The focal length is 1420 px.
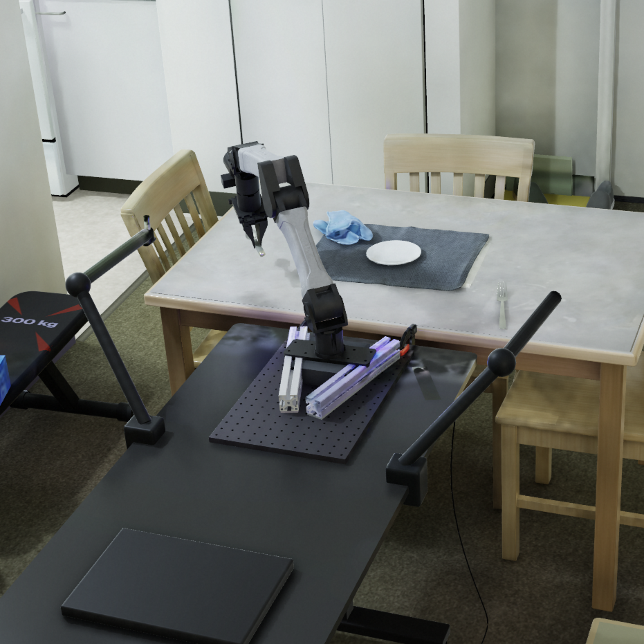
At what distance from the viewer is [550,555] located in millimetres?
3730

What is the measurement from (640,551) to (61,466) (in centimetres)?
170.7

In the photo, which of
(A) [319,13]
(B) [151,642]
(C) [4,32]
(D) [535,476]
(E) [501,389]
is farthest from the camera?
(A) [319,13]

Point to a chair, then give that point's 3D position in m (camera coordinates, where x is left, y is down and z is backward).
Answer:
[561, 415], at (-0.589, 0.230, -3.495)

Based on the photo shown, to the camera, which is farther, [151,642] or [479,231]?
[479,231]

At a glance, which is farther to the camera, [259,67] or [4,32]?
[259,67]

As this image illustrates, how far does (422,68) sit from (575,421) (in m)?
2.06

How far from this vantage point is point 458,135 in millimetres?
4002

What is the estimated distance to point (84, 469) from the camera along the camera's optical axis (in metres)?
4.23

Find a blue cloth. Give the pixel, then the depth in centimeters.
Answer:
[340, 227], 371.5 centimeters

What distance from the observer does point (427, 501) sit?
3.97m

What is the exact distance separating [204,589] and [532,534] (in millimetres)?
1517

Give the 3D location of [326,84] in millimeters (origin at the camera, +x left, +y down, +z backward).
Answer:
(-18, -885, -5301)

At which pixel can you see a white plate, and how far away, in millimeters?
(394, 254), 3614 millimeters

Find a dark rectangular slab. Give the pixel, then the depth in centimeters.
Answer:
[152,583], 253.8 centimeters

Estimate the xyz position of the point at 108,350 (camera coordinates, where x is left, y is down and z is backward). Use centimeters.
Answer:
(45.6, 6.1, -303.2)

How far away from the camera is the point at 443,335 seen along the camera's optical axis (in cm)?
327.7

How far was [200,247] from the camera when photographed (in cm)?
375.8

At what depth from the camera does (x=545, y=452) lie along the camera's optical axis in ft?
12.99

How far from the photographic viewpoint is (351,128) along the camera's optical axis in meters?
5.35

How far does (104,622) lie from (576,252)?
1669 millimetres
